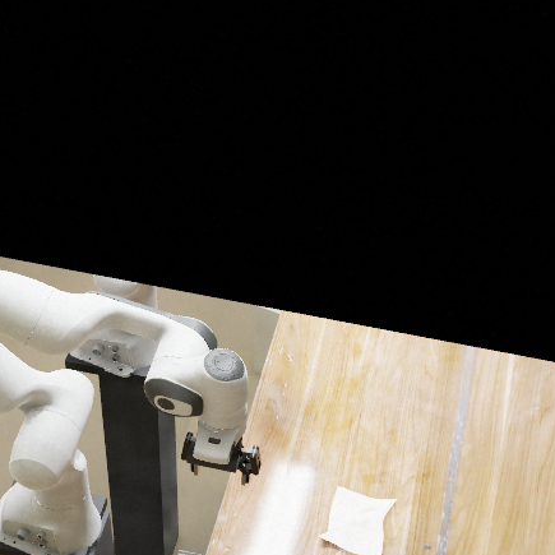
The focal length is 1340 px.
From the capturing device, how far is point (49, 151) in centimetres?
122.4

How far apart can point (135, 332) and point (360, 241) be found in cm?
127.4

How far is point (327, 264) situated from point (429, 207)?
11.9 centimetres

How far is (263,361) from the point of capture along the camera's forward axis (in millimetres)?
4160

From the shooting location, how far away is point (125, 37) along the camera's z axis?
134.6 centimetres

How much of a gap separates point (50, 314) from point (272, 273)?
3.888ft

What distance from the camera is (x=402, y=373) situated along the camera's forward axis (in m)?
3.113

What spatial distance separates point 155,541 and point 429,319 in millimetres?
2584

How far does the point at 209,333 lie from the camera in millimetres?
2378

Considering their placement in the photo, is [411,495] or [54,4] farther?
[411,495]

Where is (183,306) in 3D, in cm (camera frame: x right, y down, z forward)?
(-31.0, 9.6, 439.7)

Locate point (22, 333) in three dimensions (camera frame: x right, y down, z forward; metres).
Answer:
(-0.430, 0.095, 2.255)

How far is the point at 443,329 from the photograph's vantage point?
113.1cm

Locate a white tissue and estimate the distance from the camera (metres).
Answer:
(365, 513), 2.842 metres

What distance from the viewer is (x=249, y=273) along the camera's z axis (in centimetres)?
113.4

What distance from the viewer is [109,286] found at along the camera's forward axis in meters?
2.780

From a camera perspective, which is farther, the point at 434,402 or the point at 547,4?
the point at 434,402

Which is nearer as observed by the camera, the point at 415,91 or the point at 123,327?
the point at 415,91
